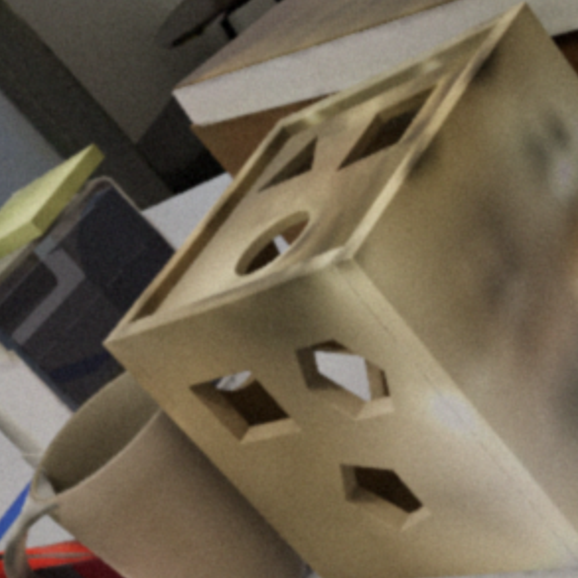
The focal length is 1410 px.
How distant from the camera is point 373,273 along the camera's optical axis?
1.402 feet

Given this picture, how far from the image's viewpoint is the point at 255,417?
55.6 cm

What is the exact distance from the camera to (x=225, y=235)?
1.800 ft

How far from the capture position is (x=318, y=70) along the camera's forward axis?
2.243ft

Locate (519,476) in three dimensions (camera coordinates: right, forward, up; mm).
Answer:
(75, 457, -61)

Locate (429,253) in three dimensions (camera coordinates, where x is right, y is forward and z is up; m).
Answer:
(0.044, 0.445, 0.011)

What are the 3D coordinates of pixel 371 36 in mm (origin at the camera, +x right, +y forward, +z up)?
(37, 635, 113)

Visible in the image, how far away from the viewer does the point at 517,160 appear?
483 millimetres

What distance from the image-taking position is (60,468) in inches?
23.65

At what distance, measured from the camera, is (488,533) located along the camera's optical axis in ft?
1.605

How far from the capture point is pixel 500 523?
1.579 feet

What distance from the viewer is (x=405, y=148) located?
0.483 meters

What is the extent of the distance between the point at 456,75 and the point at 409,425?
129 millimetres
